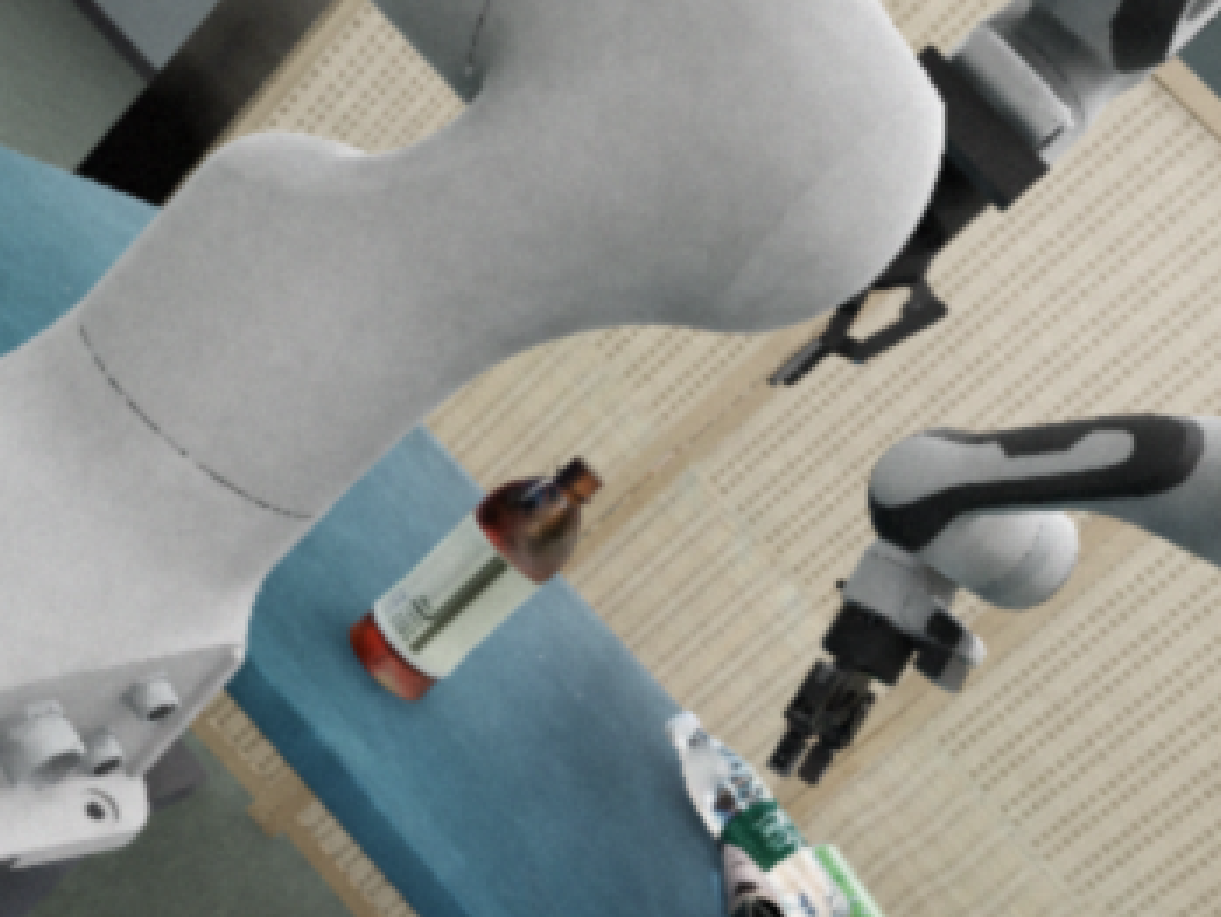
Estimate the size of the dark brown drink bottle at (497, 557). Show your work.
True span ≈ 19.0 cm
Edge pixels: (374, 677), (590, 468)
Span in pixels = √((590 - 374)² + (677 - 468)²) = 301 px
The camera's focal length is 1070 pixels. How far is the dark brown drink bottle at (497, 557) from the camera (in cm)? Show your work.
Distance = focal length · true span / span in pixels = 1070 · 19.0 / 301 = 67.5 cm
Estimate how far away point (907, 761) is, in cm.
152.3
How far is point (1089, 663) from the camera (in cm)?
146.0
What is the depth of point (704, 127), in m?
0.291
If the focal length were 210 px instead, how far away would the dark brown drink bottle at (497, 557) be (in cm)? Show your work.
Distance = focal length · true span / span in pixels = 210 · 19.0 / 301 = 13.3 cm
